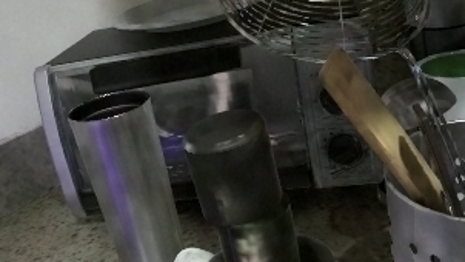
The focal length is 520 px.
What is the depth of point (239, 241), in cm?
18.2
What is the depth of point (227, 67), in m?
0.55
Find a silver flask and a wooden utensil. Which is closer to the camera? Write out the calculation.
Silver flask: pixel (139, 239), depth ≈ 51.6 cm
Wooden utensil: pixel (336, 67), depth ≈ 25.7 cm
Compare the depths: 25.7 < 51.6
Closer to the camera: wooden utensil
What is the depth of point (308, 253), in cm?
20.5
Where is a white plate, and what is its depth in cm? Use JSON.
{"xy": [176, 11], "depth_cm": 75.4}
